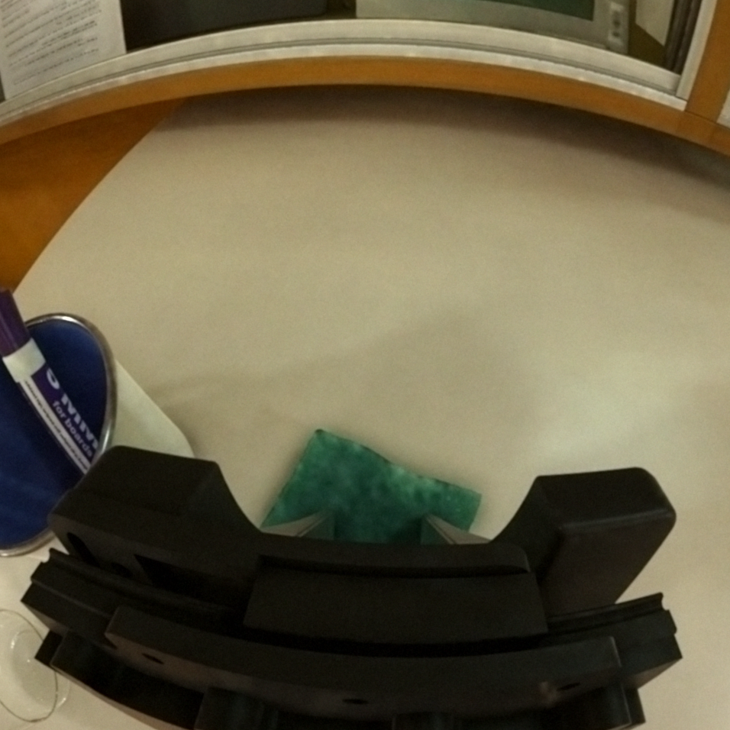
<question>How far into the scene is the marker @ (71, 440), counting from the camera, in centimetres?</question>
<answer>13.8 cm</answer>
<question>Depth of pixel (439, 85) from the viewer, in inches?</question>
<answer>10.0 in</answer>
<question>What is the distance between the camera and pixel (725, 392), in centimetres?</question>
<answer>19.2 cm</answer>
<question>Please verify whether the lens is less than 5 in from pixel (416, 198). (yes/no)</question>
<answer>no</answer>
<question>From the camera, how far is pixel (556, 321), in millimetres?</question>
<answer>226 mm</answer>
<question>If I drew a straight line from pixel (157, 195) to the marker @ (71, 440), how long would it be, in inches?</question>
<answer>10.4 in</answer>
